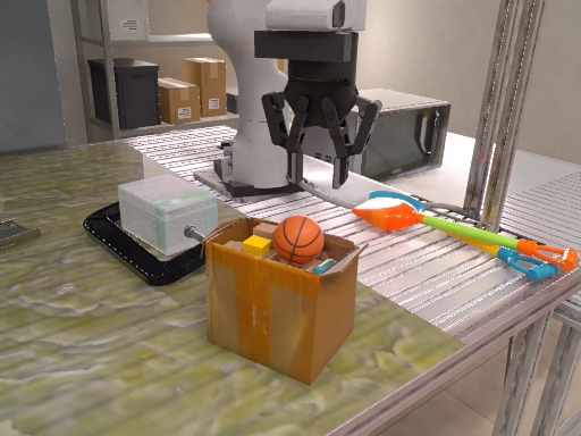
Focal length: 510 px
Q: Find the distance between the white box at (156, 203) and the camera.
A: ~85.9 cm
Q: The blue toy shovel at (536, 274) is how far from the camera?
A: ~81.5 cm
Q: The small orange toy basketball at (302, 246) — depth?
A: ~59.1 cm
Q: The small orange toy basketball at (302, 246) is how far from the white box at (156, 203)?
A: ~36.5 cm
